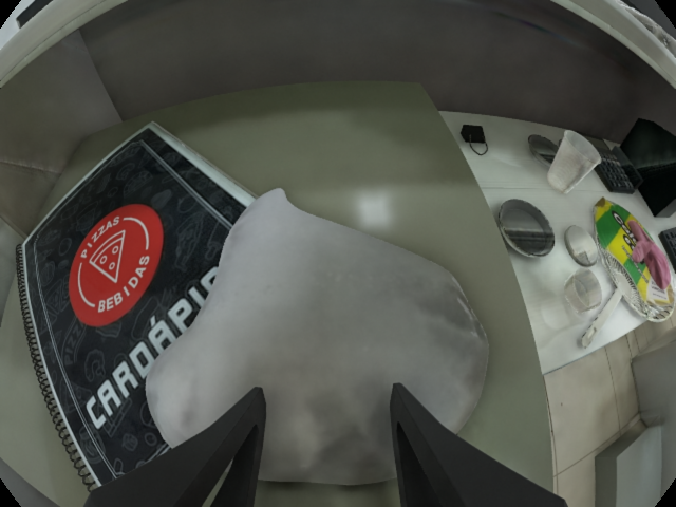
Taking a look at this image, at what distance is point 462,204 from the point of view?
185 mm

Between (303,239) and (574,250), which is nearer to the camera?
(303,239)

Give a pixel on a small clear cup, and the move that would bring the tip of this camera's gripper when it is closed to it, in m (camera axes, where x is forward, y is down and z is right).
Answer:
[581,288], offset (0.163, -0.010, 0.317)

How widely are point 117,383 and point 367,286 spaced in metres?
0.157

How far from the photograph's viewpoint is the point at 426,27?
0.992 ft

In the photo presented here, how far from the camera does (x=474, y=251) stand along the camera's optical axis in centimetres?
16.6

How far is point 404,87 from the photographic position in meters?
0.274

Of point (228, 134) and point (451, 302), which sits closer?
point (451, 302)

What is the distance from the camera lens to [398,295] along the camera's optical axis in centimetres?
12.6

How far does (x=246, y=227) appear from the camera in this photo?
0.150 m

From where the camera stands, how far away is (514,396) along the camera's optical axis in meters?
0.119

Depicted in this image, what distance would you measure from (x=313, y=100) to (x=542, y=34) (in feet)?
1.410

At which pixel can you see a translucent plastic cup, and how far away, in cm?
[580,163], 27.8 cm

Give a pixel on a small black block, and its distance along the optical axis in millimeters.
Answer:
(468, 130), 386 millimeters

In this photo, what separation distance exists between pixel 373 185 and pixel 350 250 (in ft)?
0.247

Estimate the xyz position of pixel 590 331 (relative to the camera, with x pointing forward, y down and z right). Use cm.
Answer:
(22.4, 9.1, 29.7)

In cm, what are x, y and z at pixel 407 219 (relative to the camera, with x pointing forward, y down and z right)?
(17.8, -2.2, 4.5)

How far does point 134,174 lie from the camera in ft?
0.667

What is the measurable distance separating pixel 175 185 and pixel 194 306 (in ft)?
0.358

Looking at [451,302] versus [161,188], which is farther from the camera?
[161,188]
